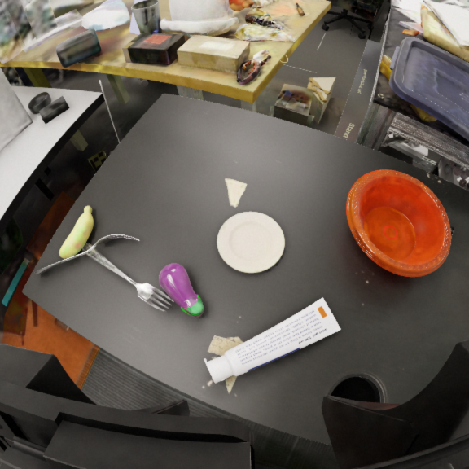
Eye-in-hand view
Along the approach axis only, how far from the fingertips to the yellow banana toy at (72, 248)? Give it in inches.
10.4
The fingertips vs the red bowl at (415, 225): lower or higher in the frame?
lower
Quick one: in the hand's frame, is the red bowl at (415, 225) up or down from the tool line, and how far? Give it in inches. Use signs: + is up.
+0.7
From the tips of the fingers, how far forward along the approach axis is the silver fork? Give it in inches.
9.6
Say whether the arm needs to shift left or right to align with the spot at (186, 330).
left
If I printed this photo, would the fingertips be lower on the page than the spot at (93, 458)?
no
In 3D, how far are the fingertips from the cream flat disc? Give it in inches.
11.3
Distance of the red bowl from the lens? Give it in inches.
16.9
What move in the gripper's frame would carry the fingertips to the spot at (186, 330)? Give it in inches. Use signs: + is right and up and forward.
(-3.3, -3.8, +8.1)
